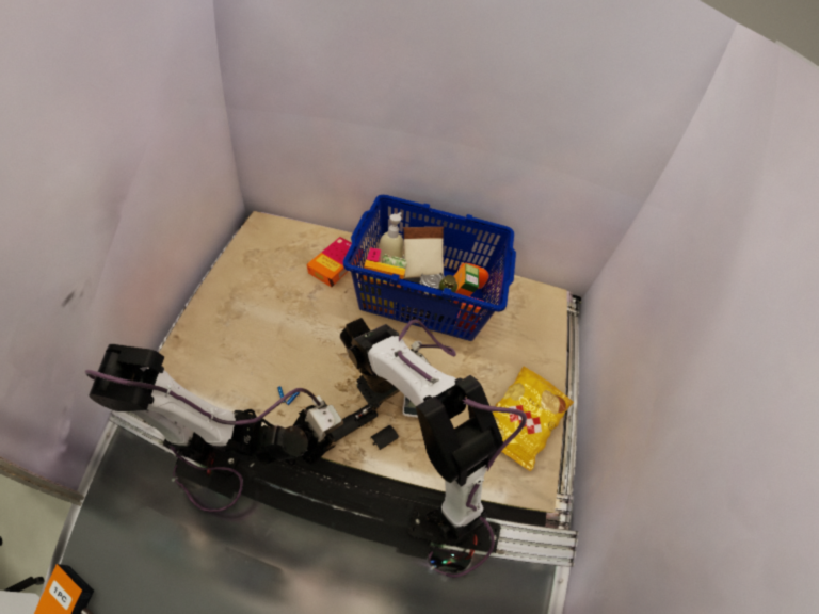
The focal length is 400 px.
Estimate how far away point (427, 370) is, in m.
0.56
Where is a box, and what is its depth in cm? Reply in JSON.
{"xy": [61, 591], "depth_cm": 47.6}
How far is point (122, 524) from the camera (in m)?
0.66
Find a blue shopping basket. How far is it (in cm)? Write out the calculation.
Location: (424, 302)
Edges: (350, 244), (508, 288)
Size in pixels = sqrt((508 - 350)**2 + (288 - 244)**2) = 164 px
Physical size ~ 39.5 cm
Depth = focal length * physical size / size in pixels = 400 * 39.5 / 164 = 96.3 cm
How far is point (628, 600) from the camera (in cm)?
49.1
